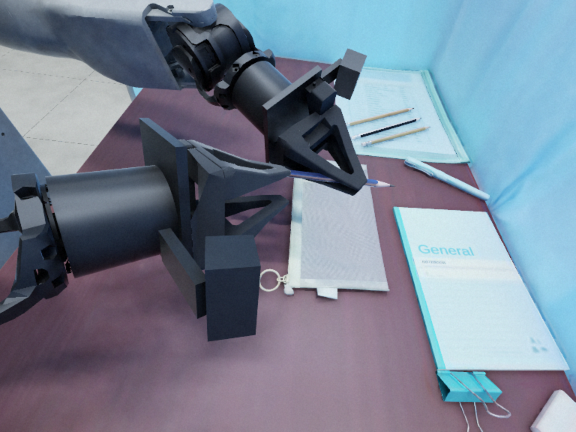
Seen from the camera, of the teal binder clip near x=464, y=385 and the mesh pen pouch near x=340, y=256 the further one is the mesh pen pouch.
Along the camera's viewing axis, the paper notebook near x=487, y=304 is 0.326 metres out.
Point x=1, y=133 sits 0.374 metres from the camera.
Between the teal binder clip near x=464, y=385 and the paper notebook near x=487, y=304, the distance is 0.109 metres.
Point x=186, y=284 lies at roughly 0.135 metres from the camera.
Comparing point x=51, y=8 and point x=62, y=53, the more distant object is point x=62, y=53.
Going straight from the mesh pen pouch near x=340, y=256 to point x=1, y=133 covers 0.439 metres.
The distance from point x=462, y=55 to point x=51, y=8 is 0.629 metres.
